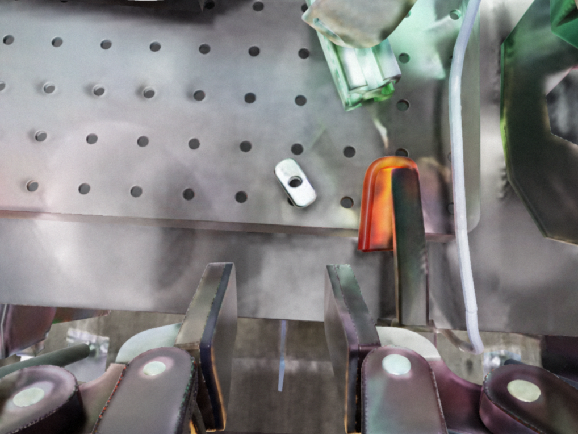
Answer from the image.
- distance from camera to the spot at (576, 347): 885 millimeters
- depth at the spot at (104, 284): 201 millimeters
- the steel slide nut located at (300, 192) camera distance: 188 millimeters
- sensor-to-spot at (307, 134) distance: 199 millimeters
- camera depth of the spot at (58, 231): 206 millimeters
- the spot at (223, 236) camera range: 204 millimeters
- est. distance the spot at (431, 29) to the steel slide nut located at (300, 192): 111 millimeters
